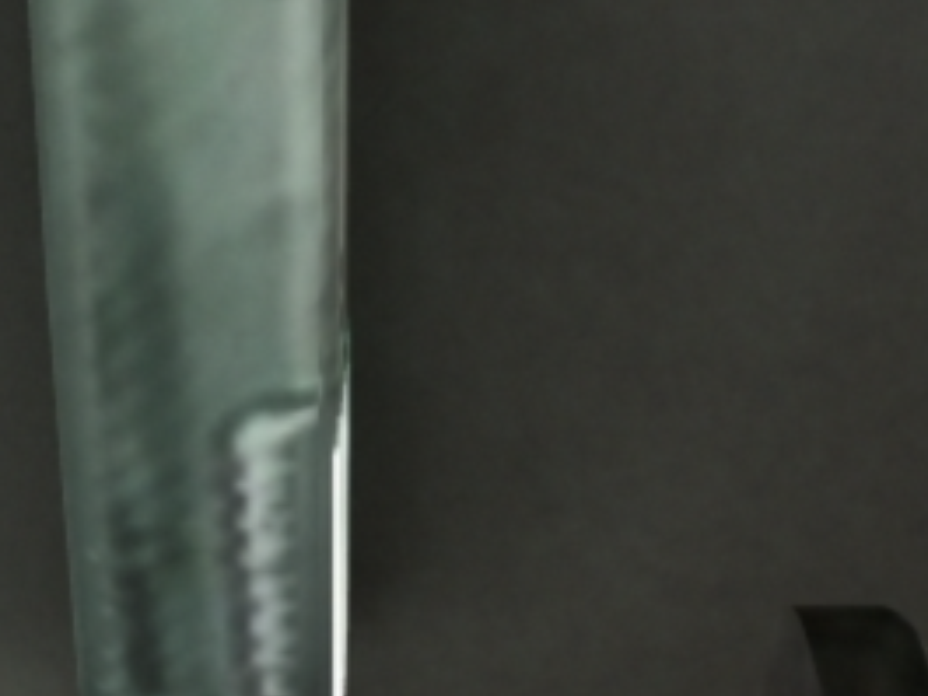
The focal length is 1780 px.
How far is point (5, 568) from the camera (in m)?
0.205
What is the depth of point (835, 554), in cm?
20.3
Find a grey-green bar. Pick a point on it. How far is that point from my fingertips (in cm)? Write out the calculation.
Where the fingertips would meet: at (249, 639), depth ≈ 10.7 cm
Grey-green bar: at (176, 337), depth ≈ 14.5 cm
Forward = object depth − fingertip depth = 14.5 − 10.7 = 3.8 cm
Right of the fingertips ≈ -0.7 cm
Down from the fingertips ≈ -1.6 cm
Straight-line distance = √(forward² + right² + down²) = √(3.8² + (-0.7)² + (-1.6)²) = 4.2 cm
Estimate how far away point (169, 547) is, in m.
0.154
